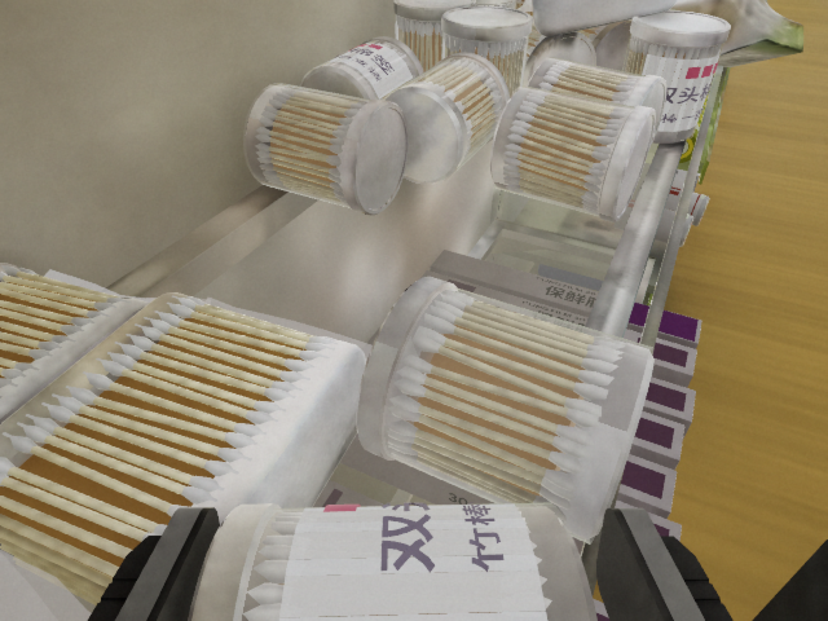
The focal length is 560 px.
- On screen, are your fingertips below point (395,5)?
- yes
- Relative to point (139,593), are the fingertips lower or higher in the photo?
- higher
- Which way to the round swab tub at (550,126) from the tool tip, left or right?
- right
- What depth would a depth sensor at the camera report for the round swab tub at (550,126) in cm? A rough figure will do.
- 28 cm
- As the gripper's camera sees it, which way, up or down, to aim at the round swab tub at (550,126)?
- up
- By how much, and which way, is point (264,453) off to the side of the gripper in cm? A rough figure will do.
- 4 cm left
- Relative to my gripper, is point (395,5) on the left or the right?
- left
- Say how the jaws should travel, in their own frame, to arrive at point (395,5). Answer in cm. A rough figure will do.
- 1 cm left, 14 cm up and 36 cm forward
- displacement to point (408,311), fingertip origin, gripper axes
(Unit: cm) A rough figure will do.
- 0 cm left, 3 cm up and 5 cm forward
